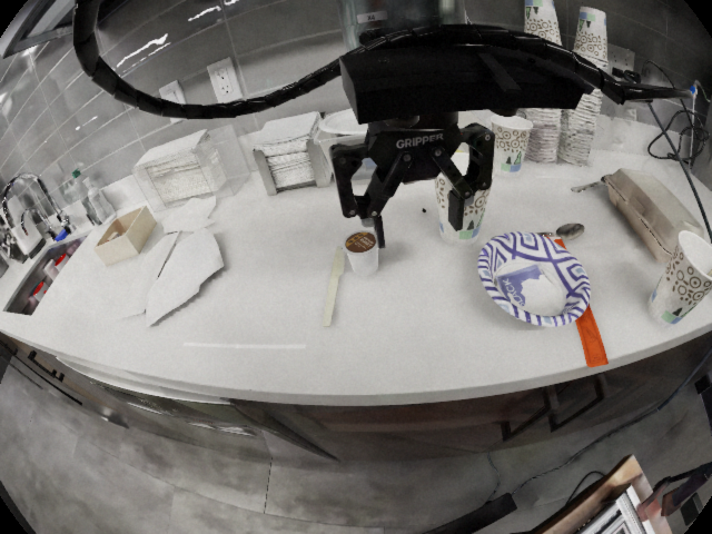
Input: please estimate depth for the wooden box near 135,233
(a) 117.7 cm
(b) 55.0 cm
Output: (b) 55.0 cm
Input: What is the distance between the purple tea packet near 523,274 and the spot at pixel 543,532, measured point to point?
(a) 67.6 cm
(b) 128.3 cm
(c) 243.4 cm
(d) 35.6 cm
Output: (d) 35.6 cm
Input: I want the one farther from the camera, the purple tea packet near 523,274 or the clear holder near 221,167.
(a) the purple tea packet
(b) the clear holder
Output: (b) the clear holder
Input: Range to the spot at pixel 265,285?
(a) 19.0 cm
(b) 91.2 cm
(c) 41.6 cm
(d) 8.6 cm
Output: (c) 41.6 cm
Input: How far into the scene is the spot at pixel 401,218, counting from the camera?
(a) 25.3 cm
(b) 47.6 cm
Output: (b) 47.6 cm
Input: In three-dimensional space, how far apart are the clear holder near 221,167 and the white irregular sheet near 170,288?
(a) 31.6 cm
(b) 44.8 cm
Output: (a) 31.6 cm
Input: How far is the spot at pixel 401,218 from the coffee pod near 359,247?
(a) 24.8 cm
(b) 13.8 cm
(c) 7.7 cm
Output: (b) 13.8 cm
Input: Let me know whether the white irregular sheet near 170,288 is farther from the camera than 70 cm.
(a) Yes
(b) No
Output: (b) No
